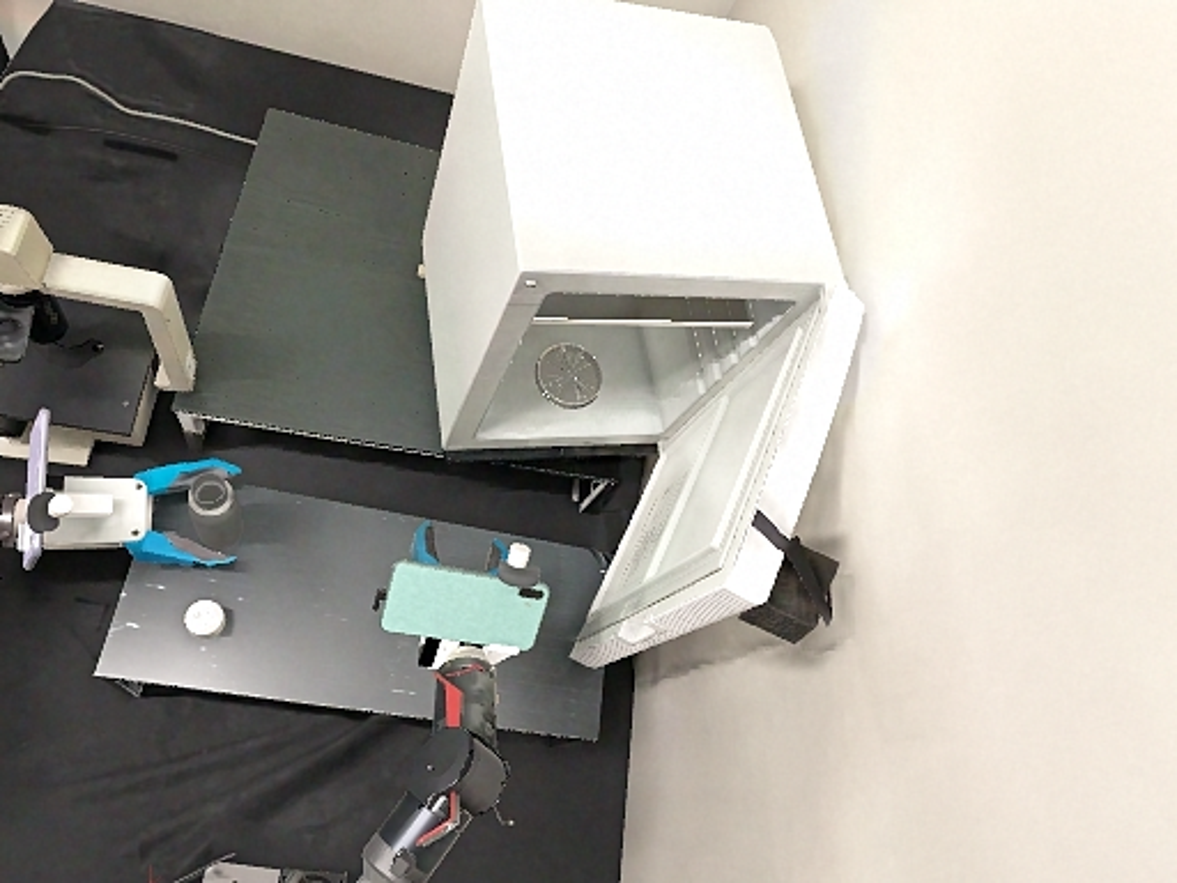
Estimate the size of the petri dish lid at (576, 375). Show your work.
Real size: about 9.2 cm
Opposite edges: (536, 375), (601, 375)
Size in the image = 601 - 536 = 65 px
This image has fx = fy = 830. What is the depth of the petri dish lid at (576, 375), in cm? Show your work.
Depth = focal length * real size / size in the image = 830 * 9.2 / 65 = 117.5 cm
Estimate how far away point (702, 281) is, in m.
0.775
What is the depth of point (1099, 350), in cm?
55.0
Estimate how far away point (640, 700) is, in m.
1.209
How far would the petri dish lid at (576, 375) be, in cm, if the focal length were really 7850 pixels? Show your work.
Depth = focal length * real size / size in the image = 7850 * 9.2 / 65 = 1111.1 cm
